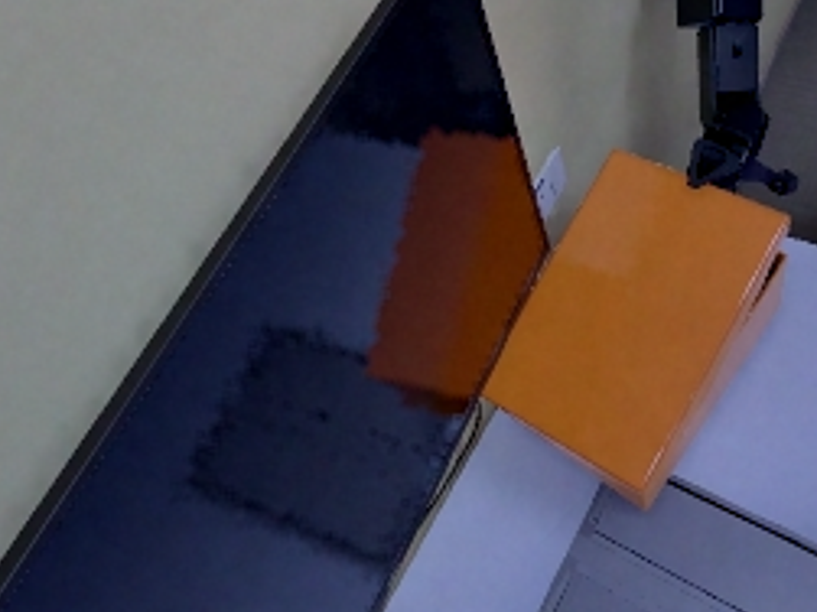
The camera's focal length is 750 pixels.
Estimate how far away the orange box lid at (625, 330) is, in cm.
98.5
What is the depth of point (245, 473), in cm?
53.9
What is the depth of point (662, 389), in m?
0.930
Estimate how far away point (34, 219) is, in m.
0.493
